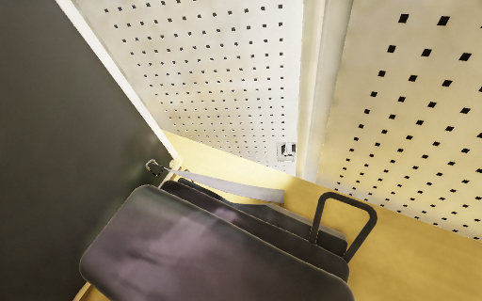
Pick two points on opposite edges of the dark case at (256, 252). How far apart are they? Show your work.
Real size ≈ 45.4 cm
Endpoints: (106, 225), (350, 269)
Size in the image = √((350 - 106)² + (269 - 225)²) = 248 px
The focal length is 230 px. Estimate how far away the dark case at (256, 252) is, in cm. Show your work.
Depth = focal length · real size / size in the image = 230 · 45.4 / 248 = 42.1 cm
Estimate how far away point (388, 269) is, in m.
0.48
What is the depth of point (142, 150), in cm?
54.7
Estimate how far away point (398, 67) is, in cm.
30.9
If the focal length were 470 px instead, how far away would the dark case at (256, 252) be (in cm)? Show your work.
Depth = focal length · real size / size in the image = 470 · 45.4 / 248 = 86.0 cm
